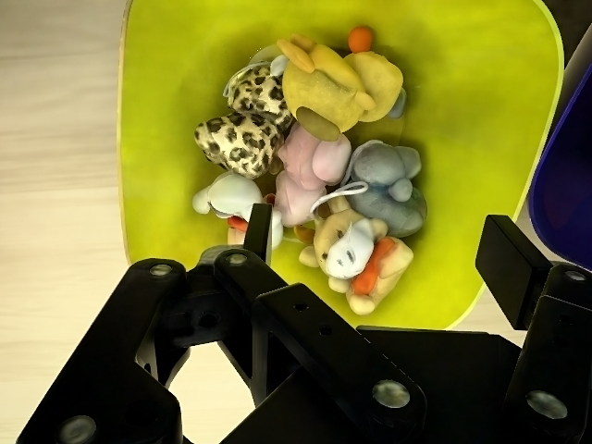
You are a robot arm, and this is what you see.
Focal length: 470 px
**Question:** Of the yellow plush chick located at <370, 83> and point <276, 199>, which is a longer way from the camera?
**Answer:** point <276, 199>

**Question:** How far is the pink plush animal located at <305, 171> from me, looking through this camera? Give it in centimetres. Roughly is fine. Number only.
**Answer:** 27

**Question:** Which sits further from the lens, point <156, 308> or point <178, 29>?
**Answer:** point <178, 29>

